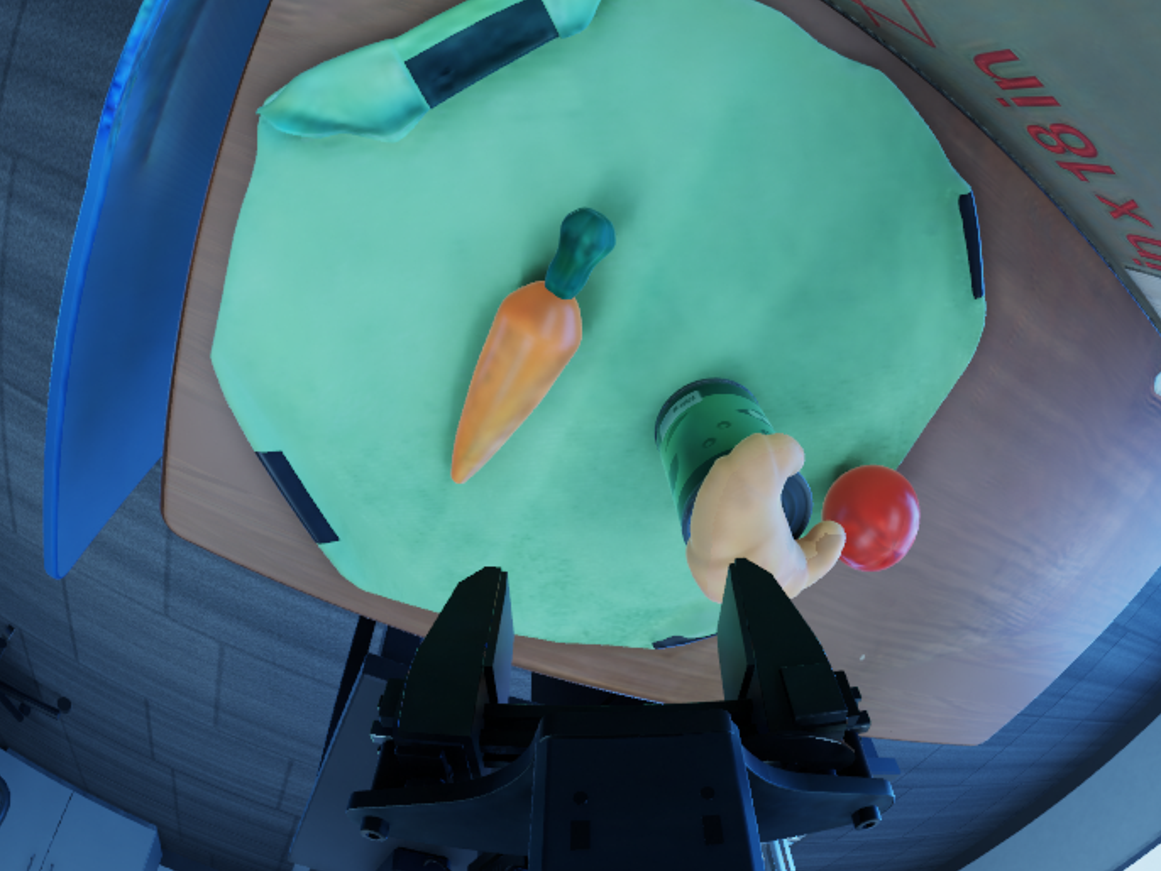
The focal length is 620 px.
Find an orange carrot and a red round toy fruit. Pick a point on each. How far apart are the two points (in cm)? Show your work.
Orange carrot: at (527, 337), depth ≈ 19.5 cm
Red round toy fruit: at (880, 540), depth ≈ 22.8 cm
Difference across the image ≈ 15.8 cm
Depth difference = 22.8 - 19.5 = 3.3 cm
Straight-line distance = √(difference across the image² + depth difference²) = √(15.8² + 3.3²) = 16.1 cm
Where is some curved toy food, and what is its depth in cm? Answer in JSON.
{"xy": [750, 530], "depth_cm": 16.9}
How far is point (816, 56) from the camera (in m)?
0.184
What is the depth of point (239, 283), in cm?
20.9
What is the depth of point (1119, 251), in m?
0.210
